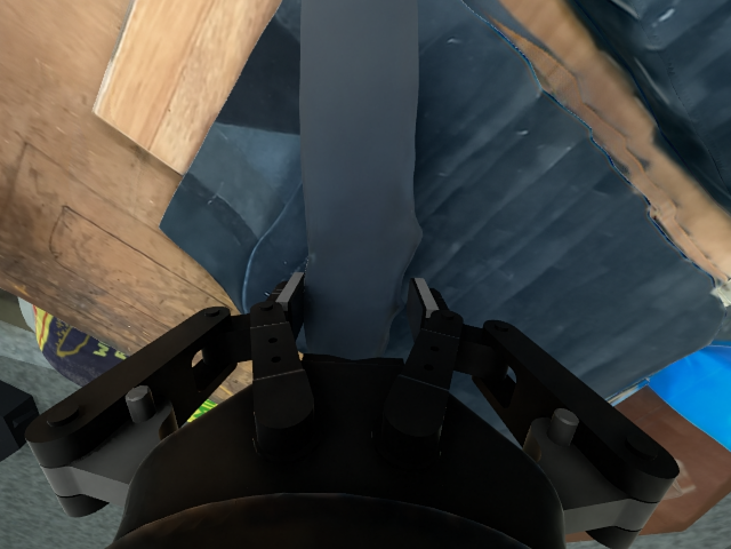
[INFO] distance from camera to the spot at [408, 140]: 5.0 in
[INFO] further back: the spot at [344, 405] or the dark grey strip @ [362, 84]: the dark grey strip @ [362, 84]
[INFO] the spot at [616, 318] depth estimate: 8.5 in
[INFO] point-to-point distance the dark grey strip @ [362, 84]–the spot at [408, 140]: 1.1 in
